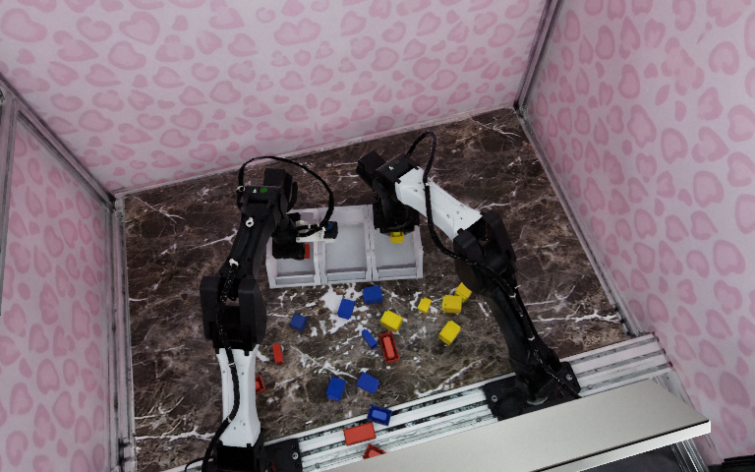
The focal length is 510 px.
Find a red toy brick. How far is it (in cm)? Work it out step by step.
Location: (353, 439)
Edge pixels: (345, 438), (374, 430)
Apparent span = sqrt((374 - 345)^2 + (438 - 430)^2) = 30 px
Real span: about 6.2 cm
Distance = focal length * real span / apparent span = 510 * 6.2 / 30 = 105.4 cm
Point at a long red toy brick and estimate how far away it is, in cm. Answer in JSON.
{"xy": [390, 344], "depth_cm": 115.5}
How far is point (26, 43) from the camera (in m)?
0.980
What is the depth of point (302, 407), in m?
1.118
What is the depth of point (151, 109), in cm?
119.9
